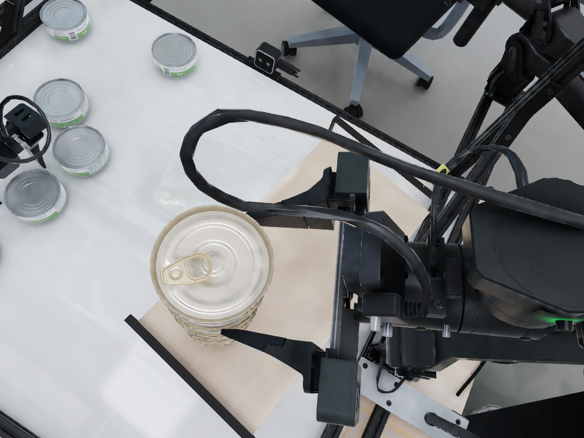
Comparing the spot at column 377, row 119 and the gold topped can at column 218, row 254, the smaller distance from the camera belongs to the gold topped can at column 218, row 254.
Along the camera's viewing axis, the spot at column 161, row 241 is twenty-nine centimetres out.
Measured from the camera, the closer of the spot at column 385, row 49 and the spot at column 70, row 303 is the spot at column 70, row 303.
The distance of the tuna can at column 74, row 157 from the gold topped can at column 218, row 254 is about fifty-three centimetres.
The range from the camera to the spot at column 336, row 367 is twenty-five centimetres.
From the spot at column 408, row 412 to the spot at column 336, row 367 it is forty-seven centimetres.
